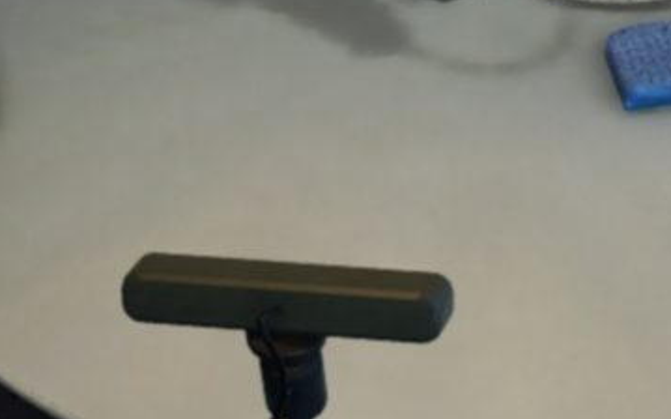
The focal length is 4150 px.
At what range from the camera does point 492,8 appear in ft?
9.413

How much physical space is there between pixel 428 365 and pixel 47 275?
10.60 inches

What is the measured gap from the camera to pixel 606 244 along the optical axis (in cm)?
269.7

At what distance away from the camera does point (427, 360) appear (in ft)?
8.655

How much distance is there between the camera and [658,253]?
8.813 feet

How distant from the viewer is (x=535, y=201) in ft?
8.960

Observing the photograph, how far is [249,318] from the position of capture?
219.1 cm

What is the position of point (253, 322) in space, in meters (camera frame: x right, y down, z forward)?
(-0.043, 0.060, 2.191)

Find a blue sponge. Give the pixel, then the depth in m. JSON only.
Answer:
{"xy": [640, 70], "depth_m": 2.780}

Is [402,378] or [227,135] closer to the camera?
[402,378]

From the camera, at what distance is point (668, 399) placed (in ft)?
8.514

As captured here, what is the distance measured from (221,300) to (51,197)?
601 millimetres

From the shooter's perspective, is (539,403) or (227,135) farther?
(227,135)

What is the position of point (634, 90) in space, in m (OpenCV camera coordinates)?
(0.200, -0.079, 2.768)

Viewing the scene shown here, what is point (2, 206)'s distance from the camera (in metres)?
2.774

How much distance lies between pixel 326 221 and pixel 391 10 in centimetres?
20.9

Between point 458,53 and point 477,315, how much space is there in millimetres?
249
